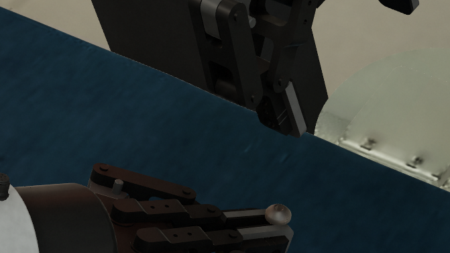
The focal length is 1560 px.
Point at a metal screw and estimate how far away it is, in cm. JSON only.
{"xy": [282, 212], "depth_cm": 86.8}
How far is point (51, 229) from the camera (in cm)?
76.3
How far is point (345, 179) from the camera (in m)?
1.129
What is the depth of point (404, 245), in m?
1.081
